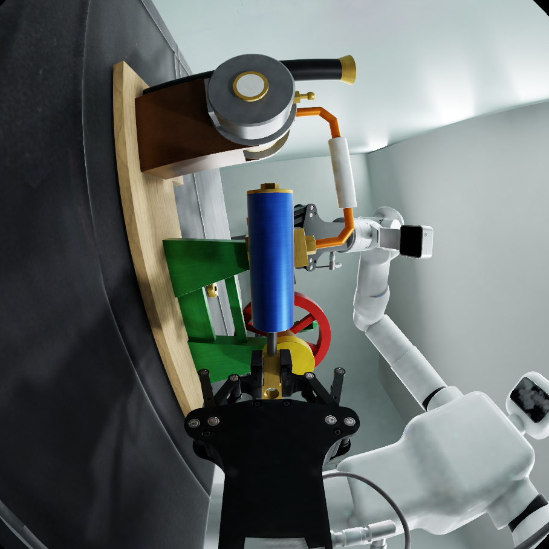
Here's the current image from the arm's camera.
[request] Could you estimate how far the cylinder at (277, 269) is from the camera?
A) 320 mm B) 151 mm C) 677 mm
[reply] B
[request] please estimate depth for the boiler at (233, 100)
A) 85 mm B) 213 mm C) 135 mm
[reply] C
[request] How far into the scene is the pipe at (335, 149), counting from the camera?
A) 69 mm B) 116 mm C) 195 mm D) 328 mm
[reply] C
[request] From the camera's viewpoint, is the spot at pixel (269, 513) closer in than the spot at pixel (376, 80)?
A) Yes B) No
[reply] A
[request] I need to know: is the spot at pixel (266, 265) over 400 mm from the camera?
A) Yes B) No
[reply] B
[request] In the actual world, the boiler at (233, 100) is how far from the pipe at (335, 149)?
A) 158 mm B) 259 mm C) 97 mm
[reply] C
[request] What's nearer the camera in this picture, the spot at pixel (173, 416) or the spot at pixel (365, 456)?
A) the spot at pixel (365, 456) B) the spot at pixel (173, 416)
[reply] B
